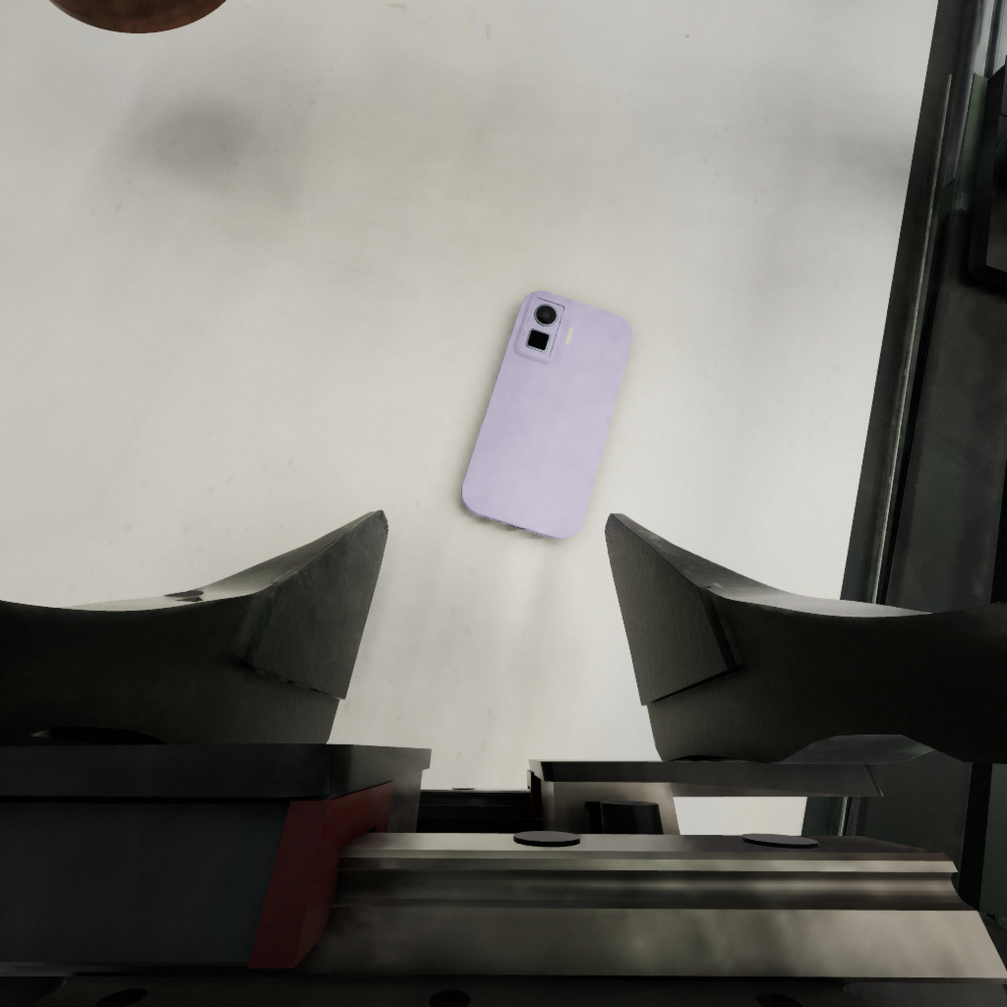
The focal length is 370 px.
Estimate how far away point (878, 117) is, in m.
0.301
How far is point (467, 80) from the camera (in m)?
0.274
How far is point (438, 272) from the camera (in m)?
0.251
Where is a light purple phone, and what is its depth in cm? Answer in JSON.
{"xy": [560, 354], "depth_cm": 23.6}
